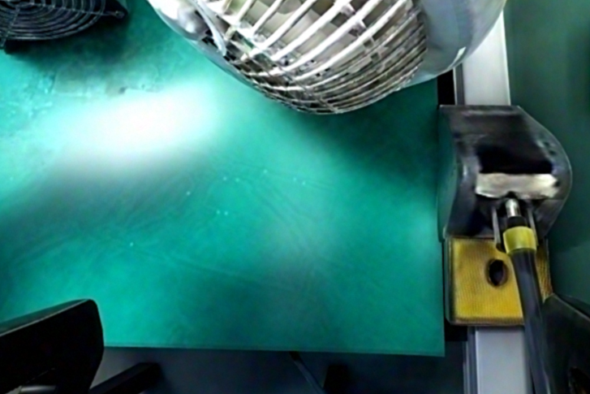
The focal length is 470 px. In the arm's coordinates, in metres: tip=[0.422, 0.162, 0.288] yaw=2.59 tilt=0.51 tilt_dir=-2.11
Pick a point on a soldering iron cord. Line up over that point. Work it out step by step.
Soldering iron cord: pixel (305, 371)
Where the gripper would land: (350, 265)
Offset right in the picture ≈ -0.041 m
Offset up in the picture ≈ -0.096 m
Picture right, in the arm's axes = (cos(yaw), sin(yaw)) = (cos(2.59), sin(2.59)) = (-0.852, 0.524)
Picture up, in the arm's axes = (-sin(yaw), cos(yaw)) = (-0.524, -0.852)
Move = offset right * picture right + offset up * picture up = -0.041 * (-0.852, 0.524) + (-0.096) * (-0.524, -0.852) = (0.085, 0.060) m
Target = tip + move = (0.422, 0.162) + (0.085, 0.060) = (0.507, 0.222) m
Distance to move = sqrt(0.085^2 + 0.060^2) = 0.104 m
Lined up already (within 0.02 m)? 0.104 >= 0.02, so no
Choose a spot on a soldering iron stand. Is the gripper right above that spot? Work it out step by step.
Soldering iron stand: pixel (484, 158)
Where the gripper would land: (350, 265)
Offset right in the picture ≈ 0.097 m
Offset up in the picture ≈ 0.079 m
Picture right, in the arm's axes = (cos(yaw), sin(yaw)) = (cos(2.59), sin(2.59)) = (-0.852, 0.524)
Picture up, in the arm's axes = (-sin(yaw), cos(yaw)) = (-0.524, -0.852)
Move = offset right * picture right + offset up * picture up = 0.097 * (-0.852, 0.524) + 0.079 * (-0.524, -0.852) = (-0.124, -0.016) m
Target = tip + move = (0.422, 0.162) + (-0.124, -0.016) = (0.298, 0.146) m
Distance to move = sqrt((-0.124)^2 + (-0.016)^2) = 0.125 m
Lined up (within 0.02 m)? 0.125 >= 0.02, so no
